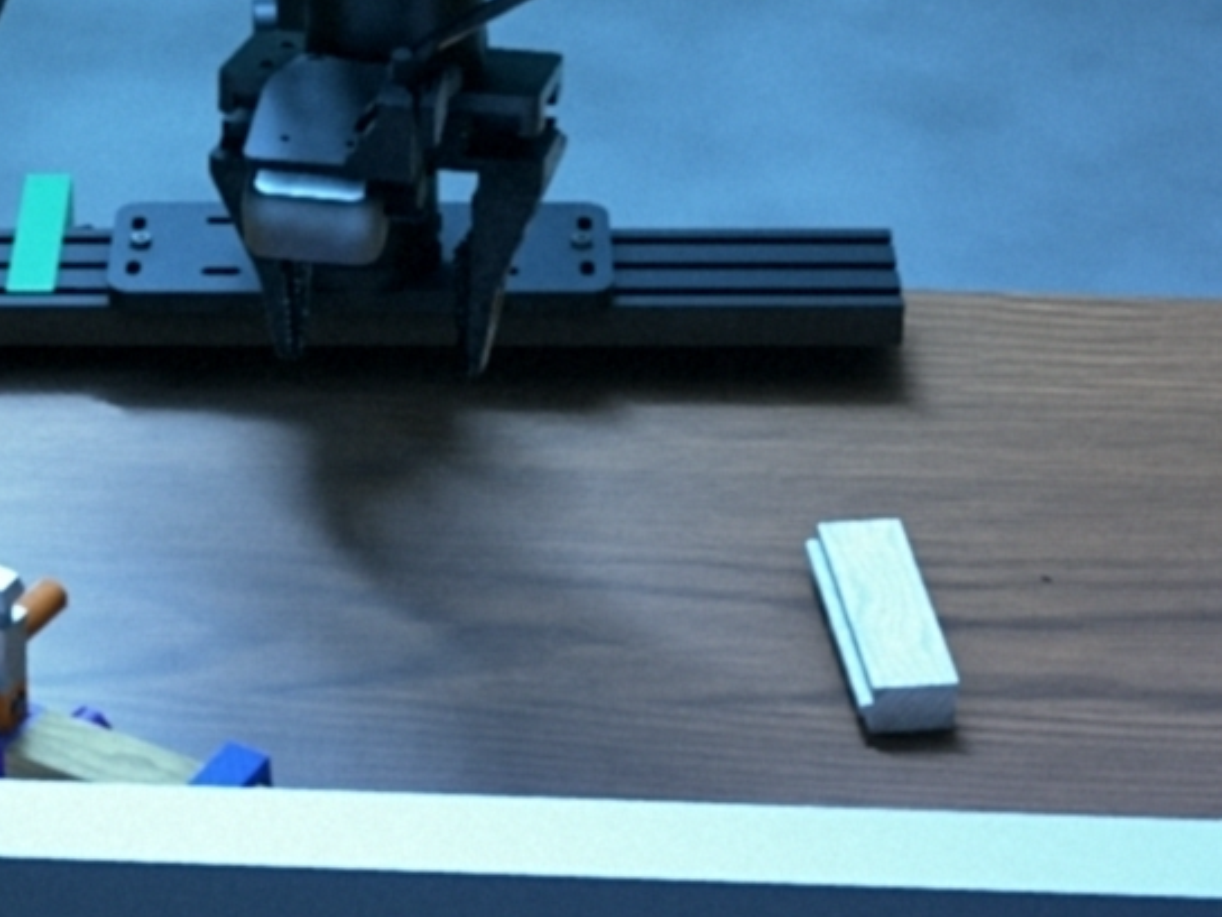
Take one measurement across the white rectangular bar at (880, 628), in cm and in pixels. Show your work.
Real size ≈ 3.6 cm
Edges: (836, 643), (932, 611)
Size in the image = √((932 − 836)² + (643 − 611)²) = 101 px
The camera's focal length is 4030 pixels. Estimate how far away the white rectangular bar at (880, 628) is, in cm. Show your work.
Depth = focal length × real size ÷ size in the image = 4030 × 3.6 ÷ 101 = 143.6 cm
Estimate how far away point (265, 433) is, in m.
1.57
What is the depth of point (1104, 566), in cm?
149.8
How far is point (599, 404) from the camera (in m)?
1.59
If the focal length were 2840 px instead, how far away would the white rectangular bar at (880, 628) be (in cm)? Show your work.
Depth = focal length × real size ÷ size in the image = 2840 × 3.6 ÷ 101 = 101.2 cm
